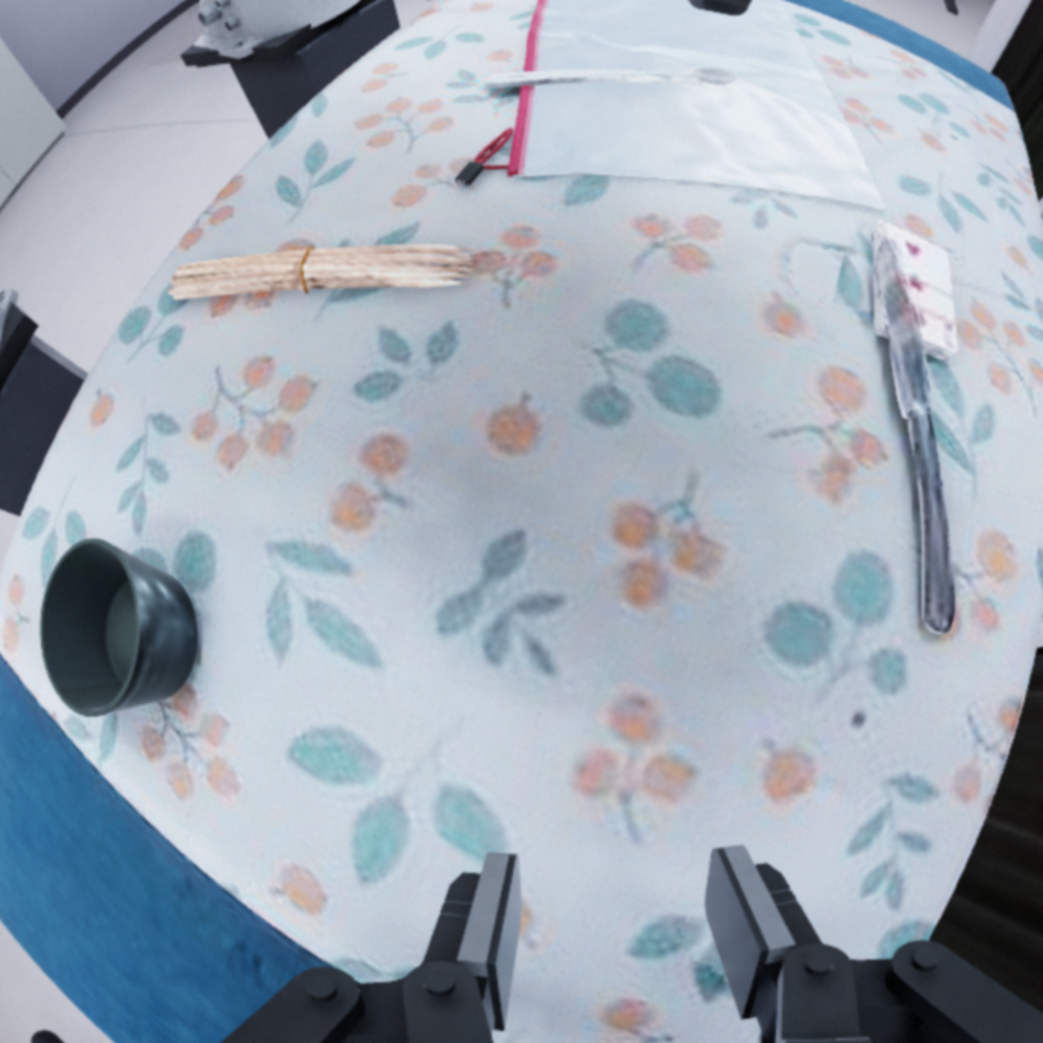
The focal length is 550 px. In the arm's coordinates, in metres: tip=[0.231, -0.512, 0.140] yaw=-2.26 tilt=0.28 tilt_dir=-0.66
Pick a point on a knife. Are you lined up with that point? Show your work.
Knife: pixel (943, 598)
Where the gripper would land: (600, 791)
Offset right in the picture ≈ 0.154 m
Offset up in the picture ≈ 0.071 m
Picture right, in the arm's axes = (cos(yaw), sin(yaw)) = (cos(-2.26), sin(-2.26)) = (-0.636, -0.772)
Picture up, in the arm's axes = (-sin(yaw), cos(yaw)) = (0.772, -0.636)
Move = offset right * picture right + offset up * picture up = 0.154 * (-0.636, -0.772) + 0.071 * (0.772, -0.636) = (-0.043, -0.164) m
New position = tip + move = (0.231, -0.512) + (-0.043, -0.164) = (0.188, -0.676) m
Distance to move = sqrt((-0.043)^2 + (-0.164)^2) = 0.170 m
Lined up (within 0.02 m)? 0.170 >= 0.02, so no
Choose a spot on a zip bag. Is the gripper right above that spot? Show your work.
Zip bag: pixel (726, 125)
Where the gripper would land: (600, 791)
Offset right in the picture ≈ 0.091 m
Offset up in the picture ≈ 0.381 m
Picture right, in the arm's axes = (cos(yaw), sin(yaw)) = (cos(-2.26), sin(-2.26)) = (-0.636, -0.772)
Picture up, in the arm's axes = (-sin(yaw), cos(yaw)) = (0.772, -0.636)
Move = offset right * picture right + offset up * picture up = 0.091 * (-0.636, -0.772) + 0.381 * (0.772, -0.636) = (0.236, -0.313) m
New position = tip + move = (0.231, -0.512) + (0.236, -0.313) = (0.467, -0.825) m
Distance to move = sqrt(0.236^2 + (-0.313)^2) = 0.392 m
Lined up (within 0.02 m)? 0.392 >= 0.02, so no
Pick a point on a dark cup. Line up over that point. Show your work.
Dark cup: pixel (117, 661)
Where the gripper would land: (600, 791)
Offset right in the picture ≈ -0.239 m
Offset up in the picture ≈ 0.036 m
Picture right, in the arm's axes = (cos(yaw), sin(yaw)) = (cos(-2.26), sin(-2.26)) = (-0.636, -0.772)
Picture up, in the arm's axes = (-sin(yaw), cos(yaw)) = (0.772, -0.636)
Move = offset right * picture right + offset up * picture up = -0.239 * (-0.636, -0.772) + 0.036 * (0.772, -0.636) = (0.180, 0.162) m
New position = tip + move = (0.231, -0.512) + (0.180, 0.162) = (0.411, -0.350) m
Distance to move = sqrt(0.180^2 + 0.162^2) = 0.242 m
Already lined up (within 0.02 m)? 0.242 >= 0.02, so no
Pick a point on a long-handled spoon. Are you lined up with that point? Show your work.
Long-handled spoon: pixel (659, 76)
Where the gripper would land: (600, 791)
Offset right in the picture ≈ 0.050 m
Offset up in the picture ≈ 0.426 m
Picture right, in the arm's axes = (cos(yaw), sin(yaw)) = (cos(-2.26), sin(-2.26)) = (-0.636, -0.772)
Picture up, in the arm's axes = (-sin(yaw), cos(yaw)) = (0.772, -0.636)
Move = offset right * picture right + offset up * picture up = 0.050 * (-0.636, -0.772) + 0.426 * (0.772, -0.636) = (0.297, -0.310) m
New position = tip + move = (0.231, -0.512) + (0.297, -0.310) = (0.528, -0.822) m
Distance to move = sqrt(0.297^2 + (-0.310)^2) = 0.429 m
Lined up (within 0.02 m)? 0.429 >= 0.02, so no
